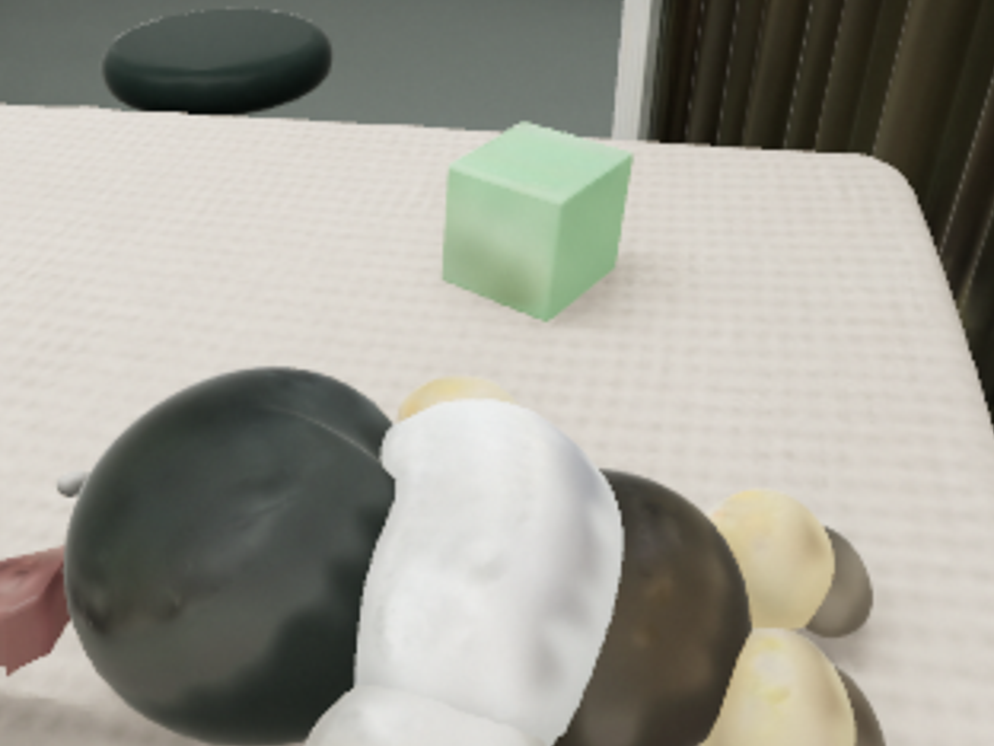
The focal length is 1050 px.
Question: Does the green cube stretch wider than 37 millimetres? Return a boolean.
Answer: True

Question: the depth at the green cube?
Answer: Approximately 382 millimetres.

